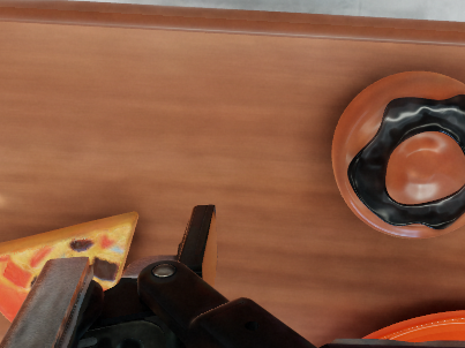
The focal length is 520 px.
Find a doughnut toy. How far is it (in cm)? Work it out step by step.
Position in the image: (409, 186)
Endpoints: (419, 71), (419, 238)
Size in the image = 238 - 71 = 167 px
Real size ≈ 5.9 cm
Distance = focal length * real size / size in the image = 520 * 5.9 / 167 = 18.4 cm
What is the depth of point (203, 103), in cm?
20.0
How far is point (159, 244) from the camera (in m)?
0.223
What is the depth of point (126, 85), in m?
0.199
